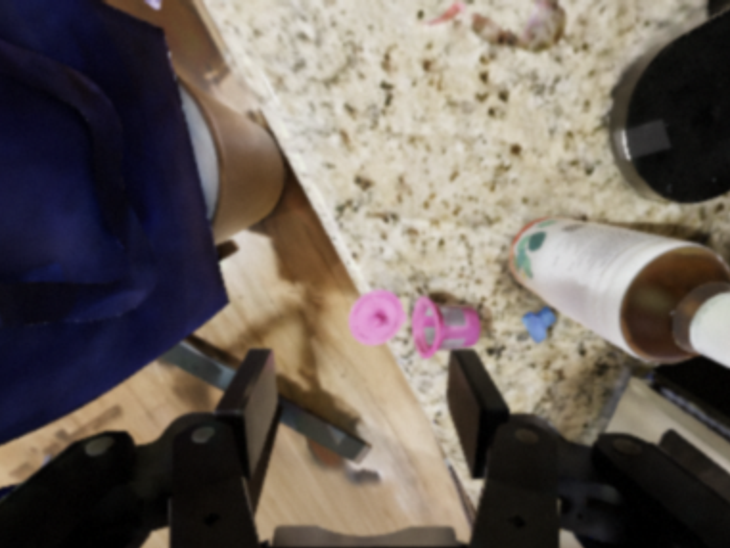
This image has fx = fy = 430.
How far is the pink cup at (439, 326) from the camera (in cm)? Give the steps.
Real size ≈ 6.0 cm
Endpoints: (411, 326), (480, 326)
Size in pixels = 480 - 411 = 69 px
Depth = focal length · real size / size in pixels = 430 · 6.0 / 69 = 37.4 cm
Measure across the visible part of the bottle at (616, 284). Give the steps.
Real size ≈ 6.1 cm
Endpoints: (590, 329), (647, 234)
Size in pixels = √((647 - 590)² + (329 - 234)²) = 111 px
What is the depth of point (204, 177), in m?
0.53
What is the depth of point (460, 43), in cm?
31.8
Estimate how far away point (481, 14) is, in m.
0.31
